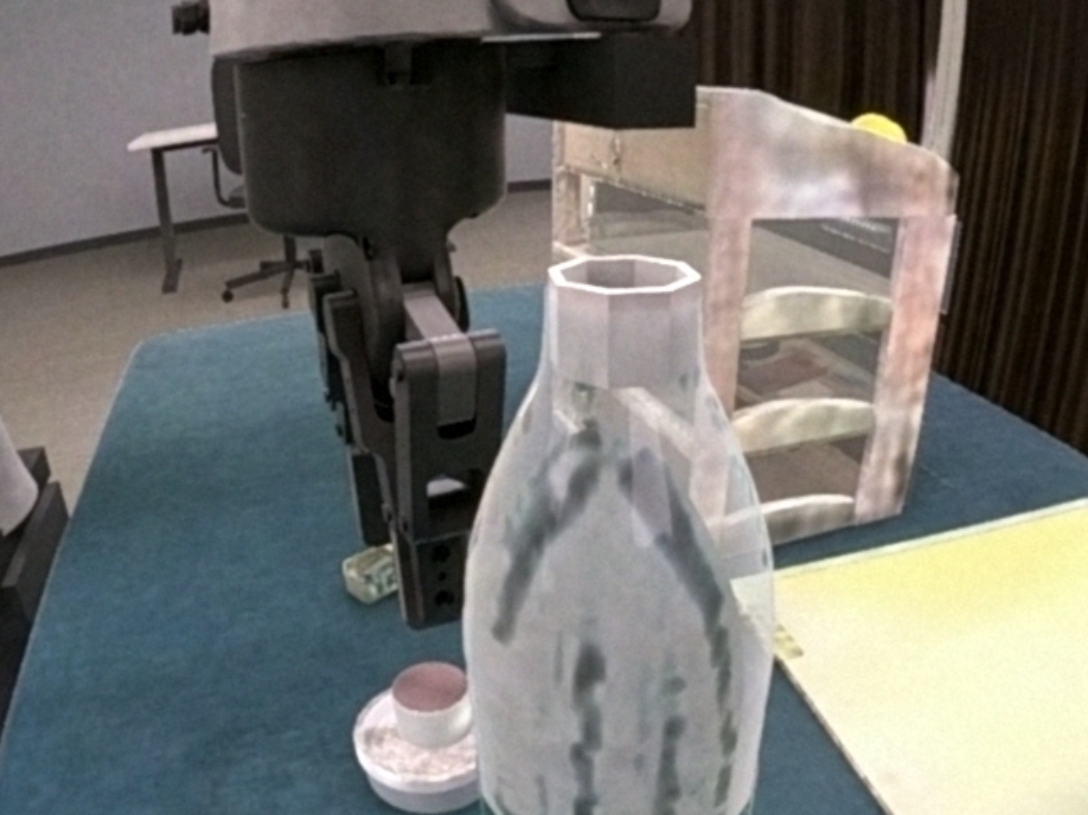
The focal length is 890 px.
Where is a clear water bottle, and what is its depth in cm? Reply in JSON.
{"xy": [620, 738], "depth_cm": 14.7}
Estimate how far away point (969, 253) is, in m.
1.058
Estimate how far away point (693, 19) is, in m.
0.930
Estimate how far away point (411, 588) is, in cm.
26.3
